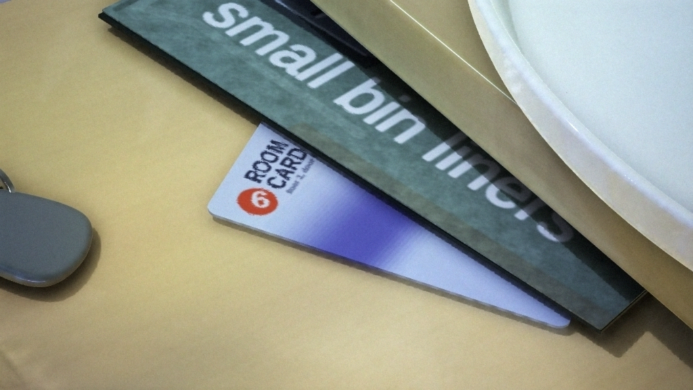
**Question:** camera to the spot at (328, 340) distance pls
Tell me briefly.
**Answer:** Maybe 0.338 m.

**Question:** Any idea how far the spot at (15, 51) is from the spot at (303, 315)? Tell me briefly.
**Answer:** About 0.112 m.

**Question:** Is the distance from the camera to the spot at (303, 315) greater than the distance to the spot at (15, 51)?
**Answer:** no

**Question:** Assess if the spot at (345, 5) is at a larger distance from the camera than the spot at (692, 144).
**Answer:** yes

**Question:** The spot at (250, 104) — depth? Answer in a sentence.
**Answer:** It's 0.386 m away.

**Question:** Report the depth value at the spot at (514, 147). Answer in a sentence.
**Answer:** The camera is 0.352 m from the spot at (514, 147).

